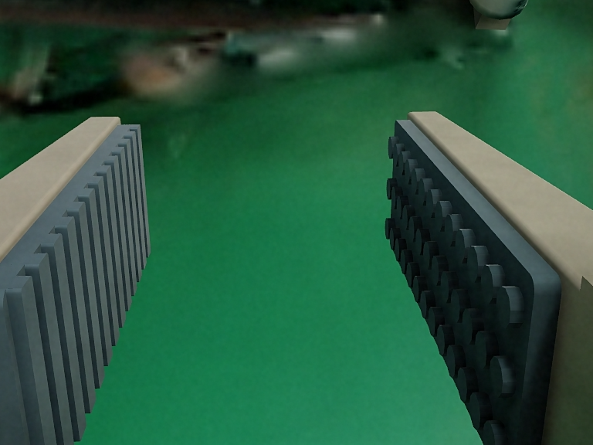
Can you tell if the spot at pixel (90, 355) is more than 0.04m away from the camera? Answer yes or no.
Yes
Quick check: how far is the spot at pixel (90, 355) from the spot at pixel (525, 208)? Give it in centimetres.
4.2cm
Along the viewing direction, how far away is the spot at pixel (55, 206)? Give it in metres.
0.065m
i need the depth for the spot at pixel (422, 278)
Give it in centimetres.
8.3cm
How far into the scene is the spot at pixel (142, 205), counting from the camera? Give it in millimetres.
99mm
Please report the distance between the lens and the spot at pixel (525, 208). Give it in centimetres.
6.1cm
